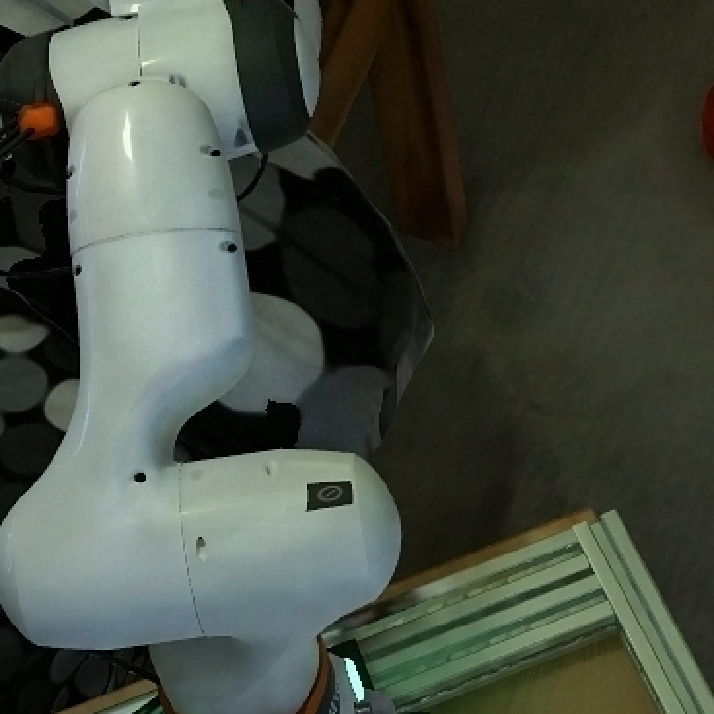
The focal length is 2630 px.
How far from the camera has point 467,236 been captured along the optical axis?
10.149 ft

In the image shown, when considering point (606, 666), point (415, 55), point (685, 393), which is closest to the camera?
point (606, 666)

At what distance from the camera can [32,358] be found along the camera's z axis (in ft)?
7.22

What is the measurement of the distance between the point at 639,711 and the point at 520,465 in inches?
38.40

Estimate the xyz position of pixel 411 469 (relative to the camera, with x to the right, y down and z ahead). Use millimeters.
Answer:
(61, 126, 2948)

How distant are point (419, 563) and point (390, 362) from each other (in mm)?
616

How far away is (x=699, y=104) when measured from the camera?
3149 millimetres

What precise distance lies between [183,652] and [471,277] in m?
1.39

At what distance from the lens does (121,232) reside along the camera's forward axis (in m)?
1.63

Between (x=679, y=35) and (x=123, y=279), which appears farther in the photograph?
(x=679, y=35)

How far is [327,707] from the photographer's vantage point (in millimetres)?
1813

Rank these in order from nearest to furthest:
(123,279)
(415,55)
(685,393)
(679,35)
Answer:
(123,279), (415,55), (685,393), (679,35)

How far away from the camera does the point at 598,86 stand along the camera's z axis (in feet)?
10.43

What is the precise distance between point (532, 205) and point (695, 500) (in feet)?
1.42

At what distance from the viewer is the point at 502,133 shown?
3.16 metres

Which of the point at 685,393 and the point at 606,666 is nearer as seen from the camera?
the point at 606,666

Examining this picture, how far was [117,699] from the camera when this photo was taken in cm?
202.8

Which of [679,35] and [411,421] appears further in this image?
[679,35]

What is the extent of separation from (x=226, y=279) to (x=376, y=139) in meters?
1.55

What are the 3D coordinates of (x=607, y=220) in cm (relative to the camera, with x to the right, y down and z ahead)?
(29.4, -15.9, 308.2)

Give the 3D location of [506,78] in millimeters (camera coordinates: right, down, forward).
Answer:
(182, -338, 3199)

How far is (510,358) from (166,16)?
51.93 inches

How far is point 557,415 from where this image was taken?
2961 mm
